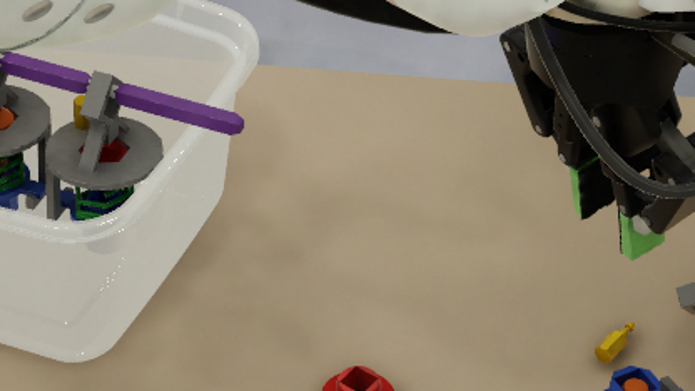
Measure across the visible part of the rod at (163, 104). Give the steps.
Real span ≈ 7.7 cm
Opposite edges: (110, 90), (243, 127)
Apparent span = √((243 - 110)² + (127 - 90)²) = 138 px
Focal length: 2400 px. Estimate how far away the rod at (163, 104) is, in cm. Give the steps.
Distance = focal length · real span / apparent span = 2400 · 7.7 / 138 = 133.9 cm
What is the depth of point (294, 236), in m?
1.39
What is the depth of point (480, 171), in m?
1.44
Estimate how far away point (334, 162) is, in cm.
144.2
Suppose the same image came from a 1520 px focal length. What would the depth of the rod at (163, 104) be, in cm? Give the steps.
Distance = focal length · real span / apparent span = 1520 · 7.7 / 138 = 84.8 cm
